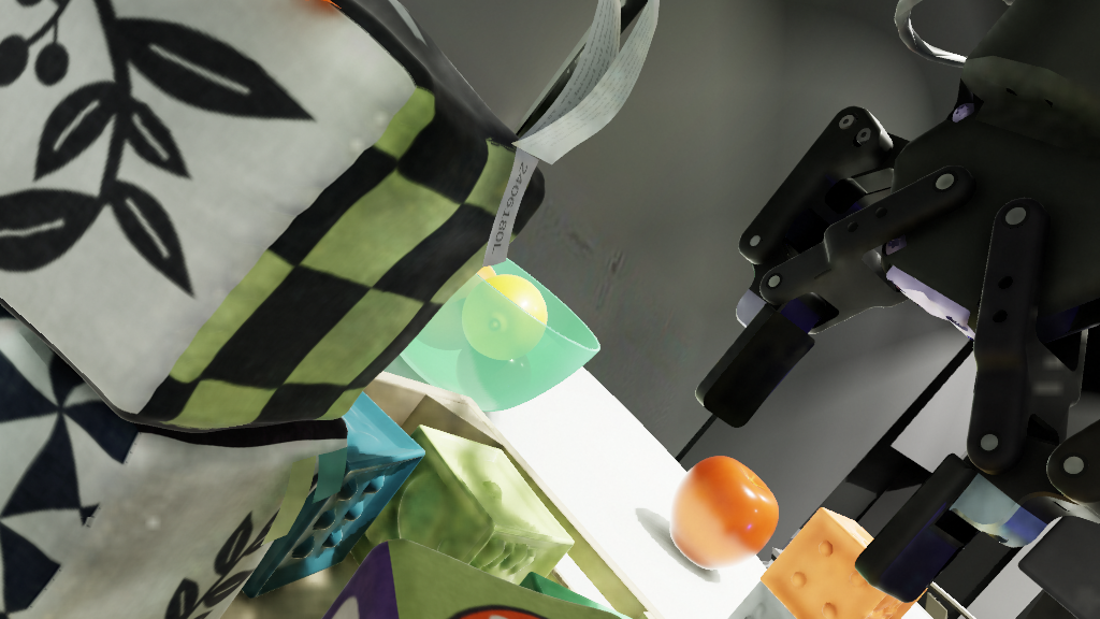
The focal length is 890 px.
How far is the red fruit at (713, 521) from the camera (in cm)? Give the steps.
Physical size ~ 7.9 cm
Edge pixels: (682, 553), (758, 477)
Size in pixels = sqrt((758 - 682)**2 + (553 - 477)**2) = 107 px
Depth = focal length * physical size / size in pixels = 890 * 7.9 / 107 = 65.7 cm
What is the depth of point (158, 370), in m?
0.141
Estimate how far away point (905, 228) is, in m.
0.246
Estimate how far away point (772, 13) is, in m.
1.711
